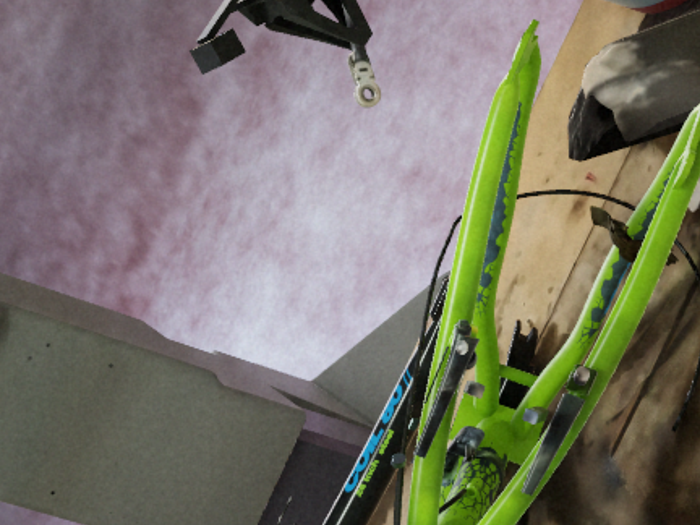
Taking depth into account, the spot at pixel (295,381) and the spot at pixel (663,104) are 113 centimeters apart.
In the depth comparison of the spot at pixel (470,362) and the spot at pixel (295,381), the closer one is the spot at pixel (470,362).
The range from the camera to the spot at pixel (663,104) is 275 centimeters.
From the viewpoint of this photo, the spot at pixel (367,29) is 278 centimeters away.
